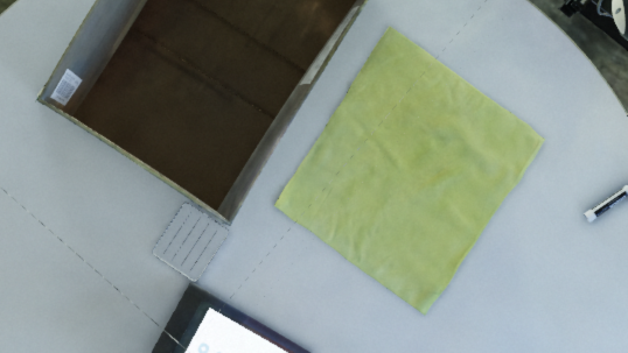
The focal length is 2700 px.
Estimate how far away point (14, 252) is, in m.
4.49
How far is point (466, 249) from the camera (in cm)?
448.5
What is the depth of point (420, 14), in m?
4.53
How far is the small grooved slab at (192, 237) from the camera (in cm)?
443.0
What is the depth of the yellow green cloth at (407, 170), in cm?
450.8
